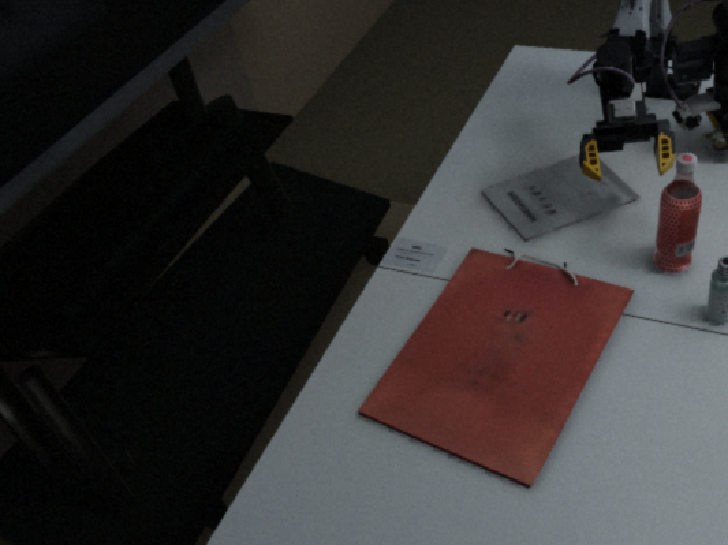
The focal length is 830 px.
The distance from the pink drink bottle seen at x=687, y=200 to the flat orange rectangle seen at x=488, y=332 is 0.37 m.
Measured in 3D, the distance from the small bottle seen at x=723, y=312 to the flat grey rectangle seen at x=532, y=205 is 0.42 m.
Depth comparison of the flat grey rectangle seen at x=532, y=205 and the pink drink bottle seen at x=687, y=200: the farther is the flat grey rectangle.
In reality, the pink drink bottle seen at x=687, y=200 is 0.06 m wide.
